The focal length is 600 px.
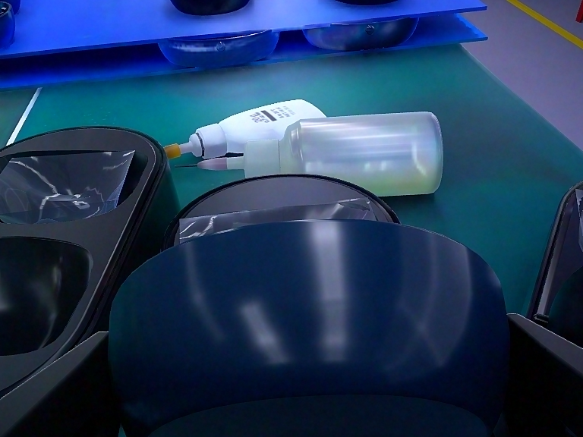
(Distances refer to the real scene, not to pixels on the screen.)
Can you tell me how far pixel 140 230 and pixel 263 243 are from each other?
152 millimetres

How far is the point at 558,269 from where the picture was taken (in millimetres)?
194

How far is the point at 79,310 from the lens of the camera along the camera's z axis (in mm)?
187

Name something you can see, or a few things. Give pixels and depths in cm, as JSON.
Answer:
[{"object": "dark oval shell", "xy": [381, 34], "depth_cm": 45.8}]

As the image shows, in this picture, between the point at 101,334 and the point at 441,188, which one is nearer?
the point at 101,334

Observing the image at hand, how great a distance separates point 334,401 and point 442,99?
1.146 feet

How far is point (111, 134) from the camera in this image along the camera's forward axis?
0.285m

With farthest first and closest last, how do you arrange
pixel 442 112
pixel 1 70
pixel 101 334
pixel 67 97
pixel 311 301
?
pixel 1 70, pixel 67 97, pixel 442 112, pixel 101 334, pixel 311 301

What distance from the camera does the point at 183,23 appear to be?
46.7 centimetres

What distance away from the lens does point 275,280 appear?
8.0 centimetres

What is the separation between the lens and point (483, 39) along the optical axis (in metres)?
0.487

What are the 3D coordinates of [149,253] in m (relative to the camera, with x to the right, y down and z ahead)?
(-0.055, 0.014, 0.233)

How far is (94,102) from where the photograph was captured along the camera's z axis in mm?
417

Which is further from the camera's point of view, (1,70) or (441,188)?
(1,70)

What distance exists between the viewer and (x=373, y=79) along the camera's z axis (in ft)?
1.417

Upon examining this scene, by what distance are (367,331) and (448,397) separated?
0.053 ft

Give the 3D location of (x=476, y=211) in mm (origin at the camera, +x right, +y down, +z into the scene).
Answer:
(91, -4, 293)

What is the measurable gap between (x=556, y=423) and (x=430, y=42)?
1.394 feet
